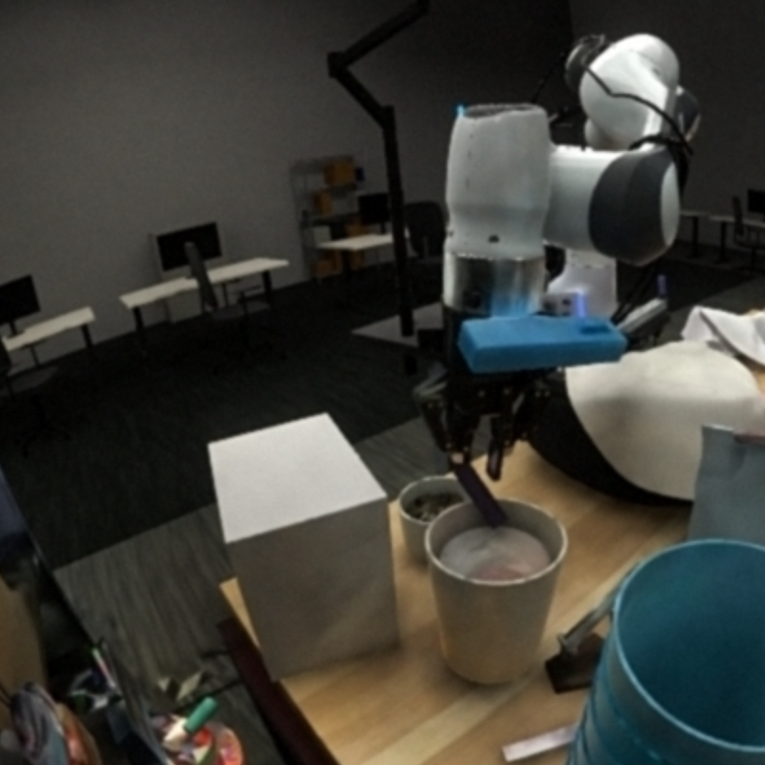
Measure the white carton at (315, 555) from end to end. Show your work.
Actual span ~ 21.1 cm
Endpoints: (281, 424), (343, 659)
Span in pixels = sqrt((343 - 281)**2 + (659 - 424)**2) = 243 px
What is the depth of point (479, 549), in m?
0.378
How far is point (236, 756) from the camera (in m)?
1.112
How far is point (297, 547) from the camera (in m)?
0.351
